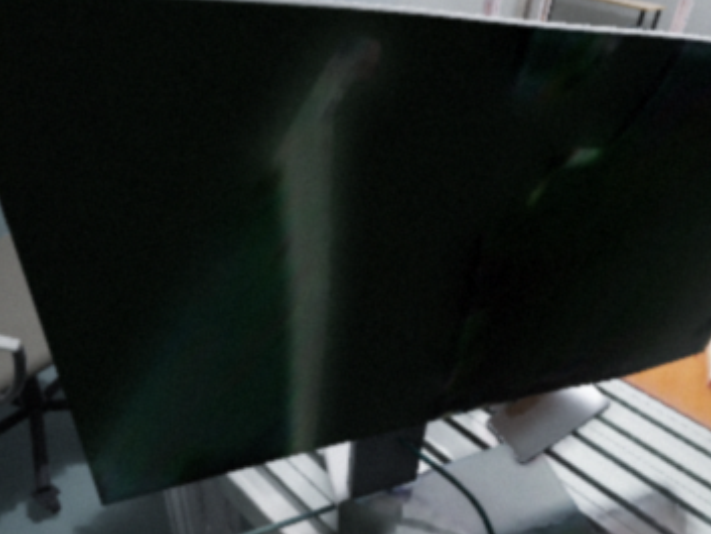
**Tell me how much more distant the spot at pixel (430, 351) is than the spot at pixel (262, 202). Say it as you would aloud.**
Ten centimetres.

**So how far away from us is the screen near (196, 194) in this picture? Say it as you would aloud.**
Twenty-seven centimetres.

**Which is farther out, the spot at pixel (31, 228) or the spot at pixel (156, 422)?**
The spot at pixel (156, 422).

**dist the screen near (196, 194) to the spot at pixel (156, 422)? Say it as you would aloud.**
Sixteen centimetres.

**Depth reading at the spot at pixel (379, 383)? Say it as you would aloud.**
Thirty-nine centimetres.

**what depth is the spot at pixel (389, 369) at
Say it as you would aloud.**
Thirty-eight centimetres.

